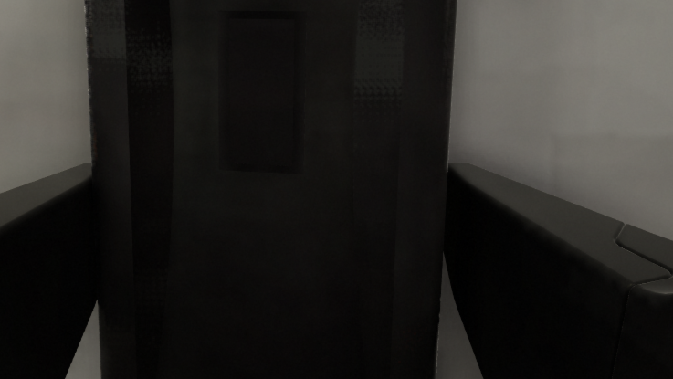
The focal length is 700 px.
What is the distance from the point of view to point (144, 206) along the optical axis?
0.309 feet

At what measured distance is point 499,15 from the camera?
0.111m

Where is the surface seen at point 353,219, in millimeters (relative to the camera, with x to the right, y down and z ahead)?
(2, 4, 92)

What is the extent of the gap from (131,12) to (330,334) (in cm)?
5.0

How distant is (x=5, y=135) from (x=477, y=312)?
92mm

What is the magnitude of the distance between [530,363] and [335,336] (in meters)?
0.027

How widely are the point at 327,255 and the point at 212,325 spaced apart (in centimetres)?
2.0

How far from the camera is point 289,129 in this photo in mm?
90

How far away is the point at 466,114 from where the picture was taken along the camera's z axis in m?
0.115

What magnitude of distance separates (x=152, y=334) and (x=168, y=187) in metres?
0.022

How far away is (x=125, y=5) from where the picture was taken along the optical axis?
0.286 feet

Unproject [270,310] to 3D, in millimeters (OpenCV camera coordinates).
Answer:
(-9, 17, 96)

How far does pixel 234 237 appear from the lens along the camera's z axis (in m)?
0.094

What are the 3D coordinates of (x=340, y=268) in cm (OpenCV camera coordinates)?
(0.0, 1.0, 9.4)

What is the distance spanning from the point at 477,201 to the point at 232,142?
33 millimetres

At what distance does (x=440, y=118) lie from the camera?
0.086 m

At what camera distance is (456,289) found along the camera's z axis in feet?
0.332

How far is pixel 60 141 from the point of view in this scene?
0.127 meters
